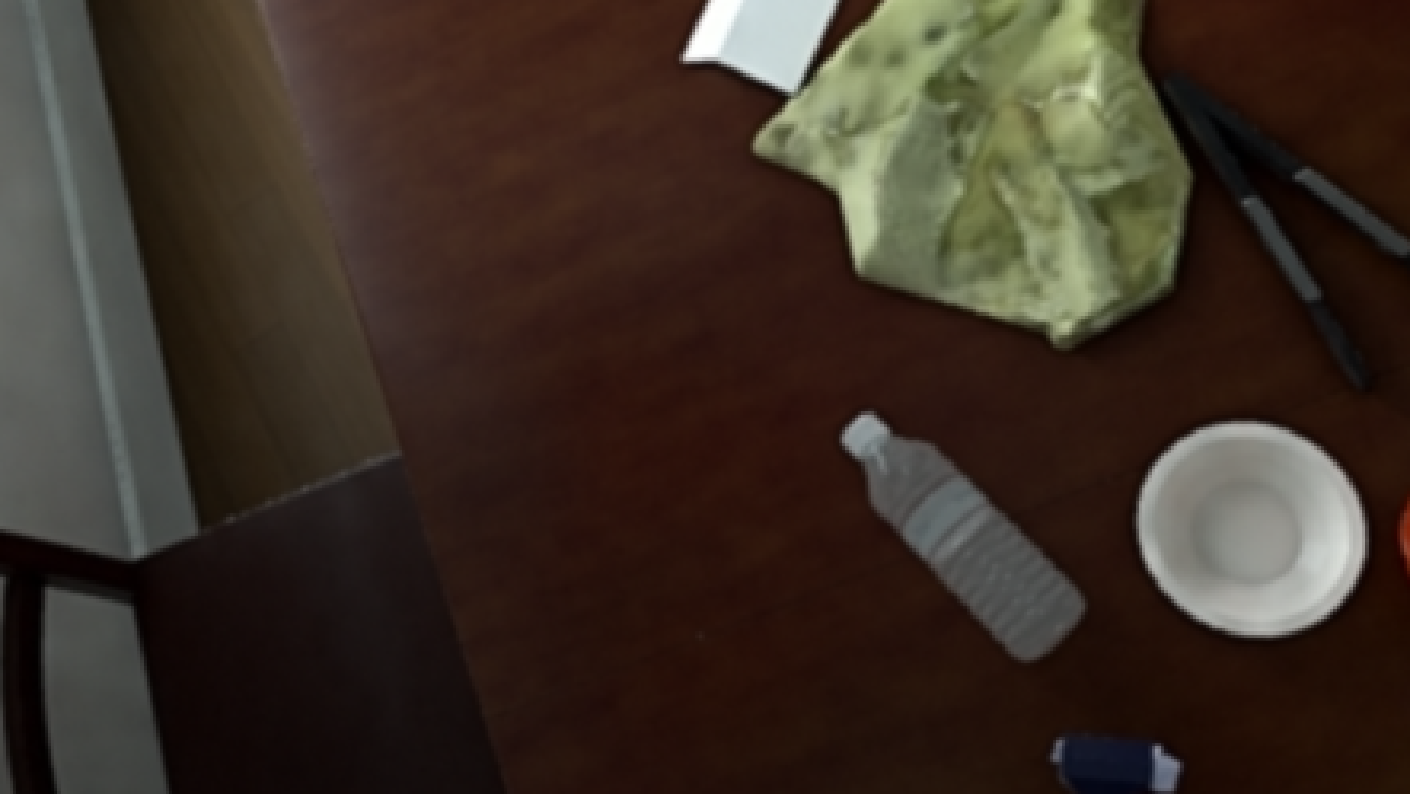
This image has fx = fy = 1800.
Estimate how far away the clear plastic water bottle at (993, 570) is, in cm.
116.5
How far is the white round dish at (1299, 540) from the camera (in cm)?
117.1
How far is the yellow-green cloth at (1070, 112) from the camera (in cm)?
137.0
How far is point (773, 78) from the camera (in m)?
1.431
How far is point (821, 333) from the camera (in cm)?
134.8
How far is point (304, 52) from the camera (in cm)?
159.3
